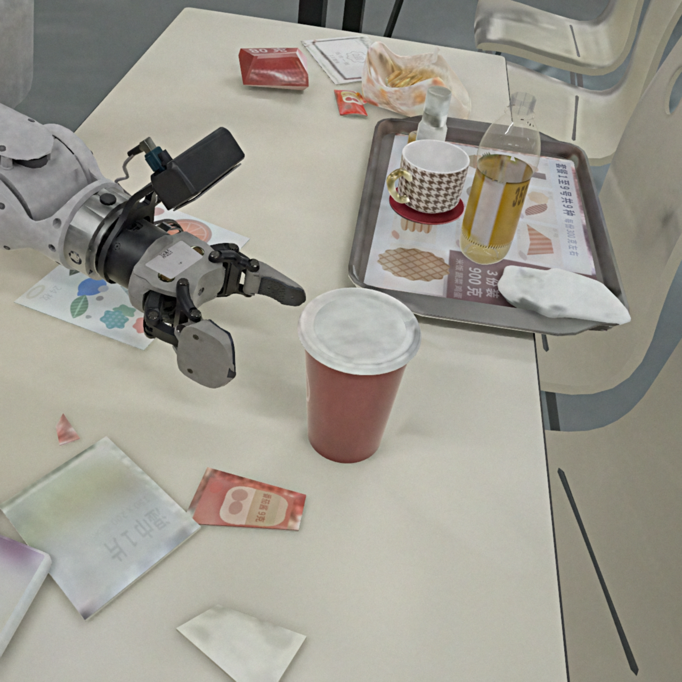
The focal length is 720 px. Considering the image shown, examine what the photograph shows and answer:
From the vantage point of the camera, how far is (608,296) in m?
0.716

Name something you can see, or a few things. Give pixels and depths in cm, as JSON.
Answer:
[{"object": "dark tray", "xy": [436, 303], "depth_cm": 71.1}, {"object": "white patterned cup", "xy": [447, 166], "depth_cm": 87.3}, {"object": "white napkin", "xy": [585, 304], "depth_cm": 70.8}, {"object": "small red packet", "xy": [222, 506], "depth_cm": 53.6}, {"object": "clear tea bottle", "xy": [496, 192], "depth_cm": 72.2}, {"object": "flat square packet", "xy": [125, 517], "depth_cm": 51.8}]

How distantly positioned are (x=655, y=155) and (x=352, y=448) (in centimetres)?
86.5

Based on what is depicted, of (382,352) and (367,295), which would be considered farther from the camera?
(367,295)

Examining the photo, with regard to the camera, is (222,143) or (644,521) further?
(644,521)

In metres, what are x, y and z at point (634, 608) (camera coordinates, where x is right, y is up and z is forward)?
(0.359, -0.327, 0.875)

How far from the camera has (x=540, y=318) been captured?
710mm

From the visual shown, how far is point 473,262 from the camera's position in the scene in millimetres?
792

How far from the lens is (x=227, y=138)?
52.4 centimetres

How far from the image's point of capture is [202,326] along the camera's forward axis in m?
0.518

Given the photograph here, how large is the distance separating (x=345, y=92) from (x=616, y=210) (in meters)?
0.548

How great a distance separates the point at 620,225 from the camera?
4.144ft

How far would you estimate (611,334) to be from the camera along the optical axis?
119.7cm

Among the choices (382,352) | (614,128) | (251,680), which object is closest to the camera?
(251,680)

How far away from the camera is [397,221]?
2.755 ft

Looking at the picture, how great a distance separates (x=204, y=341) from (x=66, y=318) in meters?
0.222

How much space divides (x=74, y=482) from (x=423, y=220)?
49.2 cm

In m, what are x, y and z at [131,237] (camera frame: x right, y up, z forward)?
(-0.165, 0.081, 0.564)
